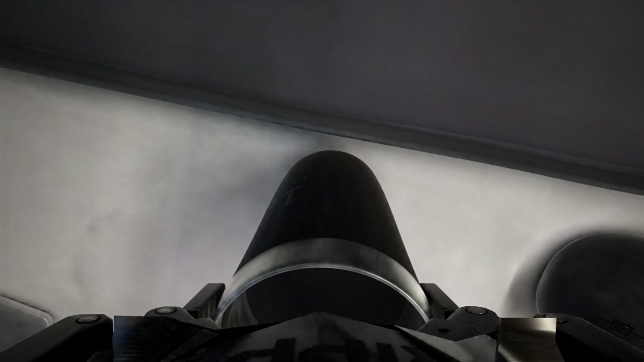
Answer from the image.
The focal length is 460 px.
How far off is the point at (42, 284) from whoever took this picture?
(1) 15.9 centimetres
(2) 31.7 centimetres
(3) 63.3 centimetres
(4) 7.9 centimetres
(2) 31.7 centimetres
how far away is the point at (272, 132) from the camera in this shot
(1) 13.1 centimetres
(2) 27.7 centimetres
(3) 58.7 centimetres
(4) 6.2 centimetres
(2) 27.7 centimetres
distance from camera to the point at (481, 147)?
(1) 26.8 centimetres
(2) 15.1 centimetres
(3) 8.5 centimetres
(1) 26.8 centimetres
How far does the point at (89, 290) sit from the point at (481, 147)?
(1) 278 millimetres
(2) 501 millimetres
(1) 278 millimetres
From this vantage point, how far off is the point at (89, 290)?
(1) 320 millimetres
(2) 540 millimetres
(1) 320 millimetres
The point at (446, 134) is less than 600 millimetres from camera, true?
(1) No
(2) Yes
(2) Yes
